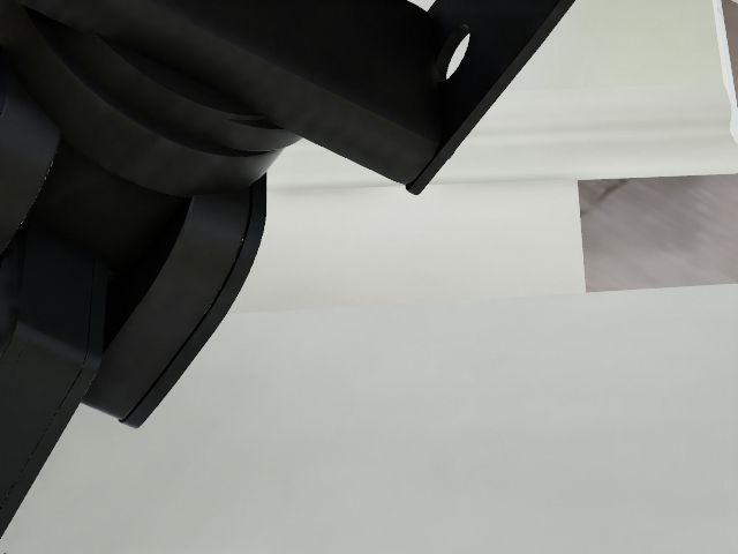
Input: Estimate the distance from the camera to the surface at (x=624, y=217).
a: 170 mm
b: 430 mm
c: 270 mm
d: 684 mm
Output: d
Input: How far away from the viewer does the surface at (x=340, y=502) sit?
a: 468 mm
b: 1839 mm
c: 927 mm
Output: a
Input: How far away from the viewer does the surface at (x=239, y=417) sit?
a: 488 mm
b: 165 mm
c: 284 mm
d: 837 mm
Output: a
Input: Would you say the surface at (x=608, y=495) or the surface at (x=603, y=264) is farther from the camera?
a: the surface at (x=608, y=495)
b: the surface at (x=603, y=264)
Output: b
